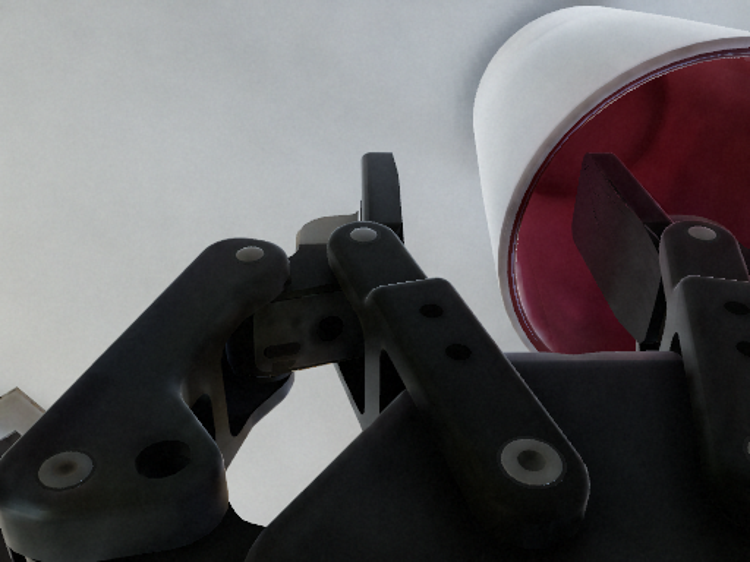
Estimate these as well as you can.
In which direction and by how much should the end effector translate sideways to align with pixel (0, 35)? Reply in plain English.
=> Around 137 millimetres left.
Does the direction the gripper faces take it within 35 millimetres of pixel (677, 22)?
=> Nope.
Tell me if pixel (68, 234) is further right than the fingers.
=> Nope.
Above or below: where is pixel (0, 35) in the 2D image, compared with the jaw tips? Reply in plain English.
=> Pixel (0, 35) appears above the jaw tips in the 2D image.
